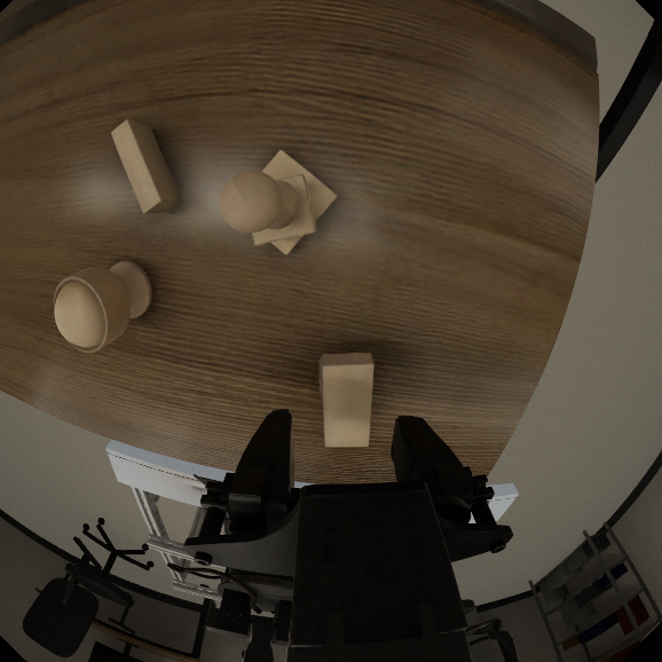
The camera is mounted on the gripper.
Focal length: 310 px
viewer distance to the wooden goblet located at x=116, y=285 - 146 mm
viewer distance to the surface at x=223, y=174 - 164 mm
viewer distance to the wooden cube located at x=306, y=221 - 141 mm
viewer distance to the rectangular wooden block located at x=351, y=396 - 172 mm
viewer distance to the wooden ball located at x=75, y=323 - 125 mm
